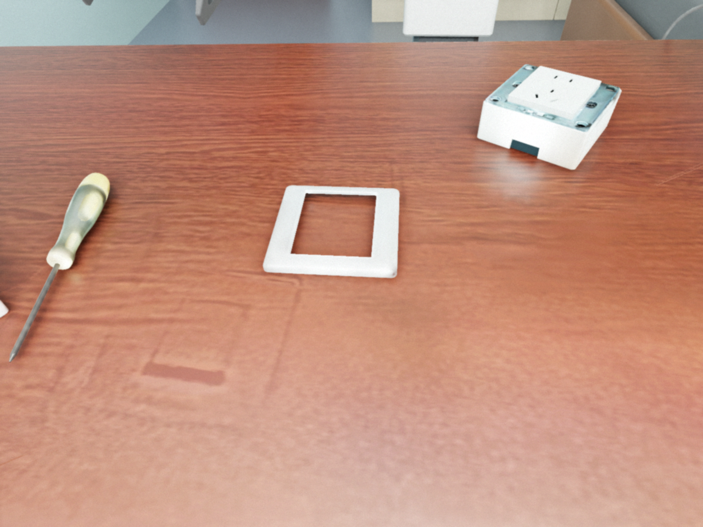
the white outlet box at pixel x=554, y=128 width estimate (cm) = 9.8
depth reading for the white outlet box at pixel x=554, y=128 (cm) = 35.7
